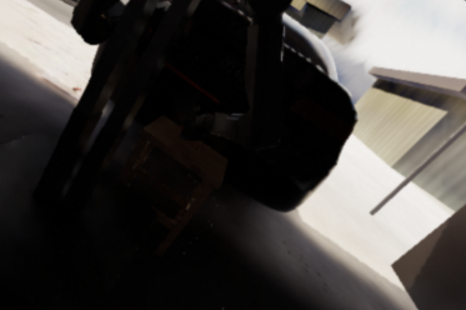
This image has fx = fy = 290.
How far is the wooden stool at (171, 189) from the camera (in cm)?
126.0
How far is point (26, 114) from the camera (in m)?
1.706
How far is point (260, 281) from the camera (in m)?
1.657
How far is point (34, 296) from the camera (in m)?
0.708
